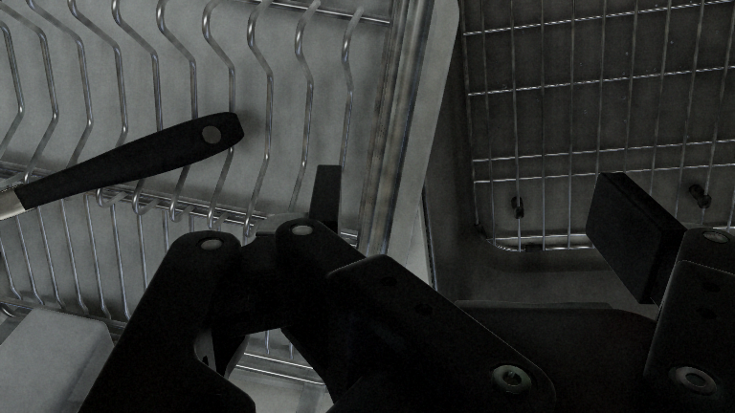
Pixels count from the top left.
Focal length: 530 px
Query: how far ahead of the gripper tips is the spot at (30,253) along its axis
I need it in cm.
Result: 21.8 cm
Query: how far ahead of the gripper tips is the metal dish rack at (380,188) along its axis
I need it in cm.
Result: 4.2 cm
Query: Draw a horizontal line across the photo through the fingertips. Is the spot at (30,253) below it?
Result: Yes
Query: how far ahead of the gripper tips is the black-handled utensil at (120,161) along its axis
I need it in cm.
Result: 12.9 cm
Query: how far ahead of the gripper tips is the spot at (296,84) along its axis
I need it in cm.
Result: 17.7 cm
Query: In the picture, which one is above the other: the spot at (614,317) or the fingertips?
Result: The fingertips
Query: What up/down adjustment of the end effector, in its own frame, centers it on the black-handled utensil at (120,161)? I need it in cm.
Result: Down: 4.5 cm
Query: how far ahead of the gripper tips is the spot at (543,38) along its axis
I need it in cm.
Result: 36.2 cm
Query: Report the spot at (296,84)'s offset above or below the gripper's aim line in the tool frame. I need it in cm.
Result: Down: 1.4 cm
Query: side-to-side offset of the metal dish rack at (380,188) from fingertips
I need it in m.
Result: Left: 0.024 m
